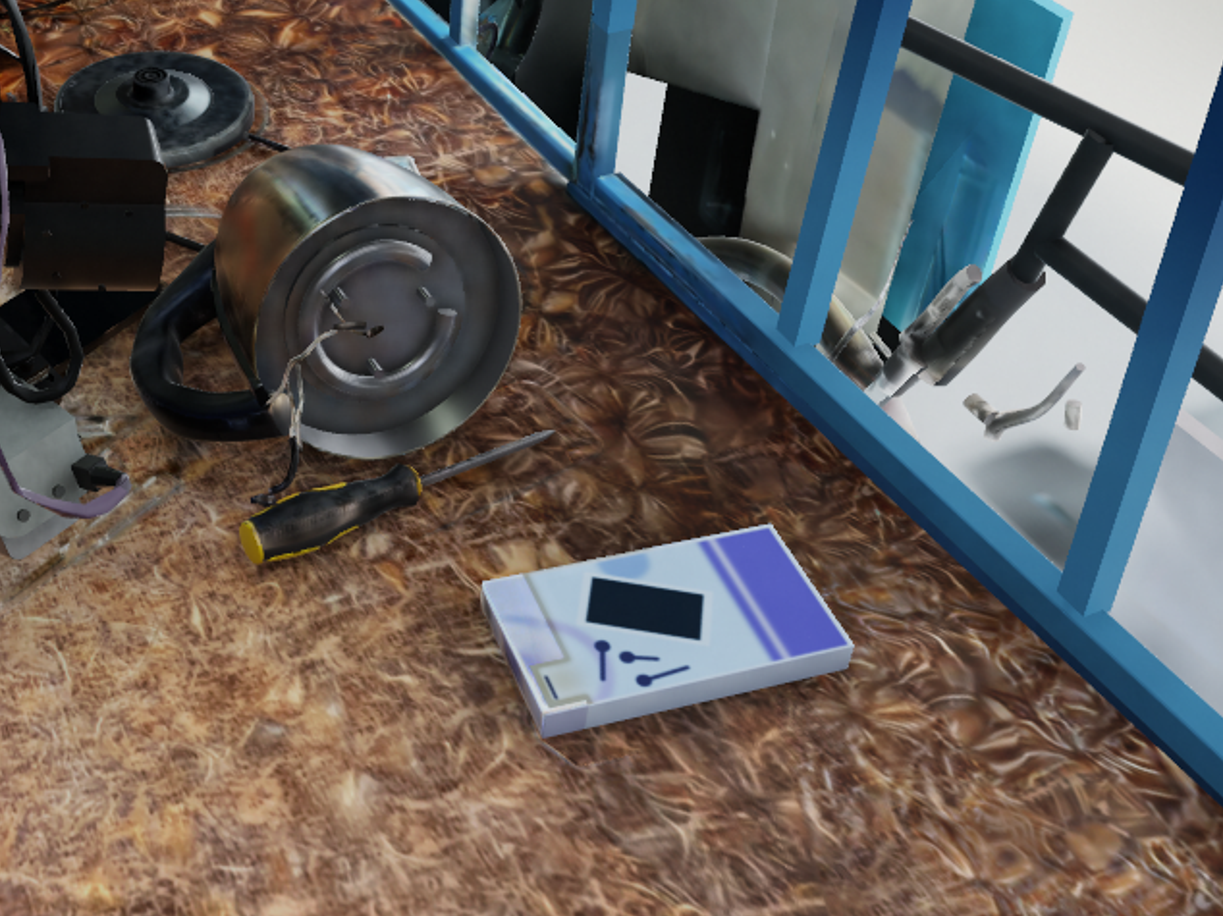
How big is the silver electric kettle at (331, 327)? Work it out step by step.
Physical size ≈ 17.1 cm
Edge pixels: (234, 441), (447, 194)
Size in pixels = √((447 − 234)² + (441 − 194)²) = 326 px
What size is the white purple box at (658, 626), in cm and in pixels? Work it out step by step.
Physical size ≈ 16.9 cm
Edge pixels: (507, 661), (817, 590)
Size in pixels = √((817 − 507)² + (661 − 590)²) = 318 px
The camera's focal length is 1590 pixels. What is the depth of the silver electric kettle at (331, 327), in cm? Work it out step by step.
Depth = focal length × physical size ÷ size in pixels = 1590 × 17.1 ÷ 326 = 83.4 cm
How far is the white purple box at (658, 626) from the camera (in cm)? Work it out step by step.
Depth = focal length × physical size ÷ size in pixels = 1590 × 16.9 ÷ 318 = 84.5 cm
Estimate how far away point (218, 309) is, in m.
0.899
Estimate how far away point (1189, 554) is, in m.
1.367
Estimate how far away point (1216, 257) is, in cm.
67.3
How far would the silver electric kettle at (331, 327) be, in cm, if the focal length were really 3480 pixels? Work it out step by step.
Depth = focal length × physical size ÷ size in pixels = 3480 × 17.1 ÷ 326 = 182.5 cm
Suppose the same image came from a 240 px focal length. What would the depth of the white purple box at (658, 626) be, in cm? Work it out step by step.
Depth = focal length × physical size ÷ size in pixels = 240 × 16.9 ÷ 318 = 12.8 cm
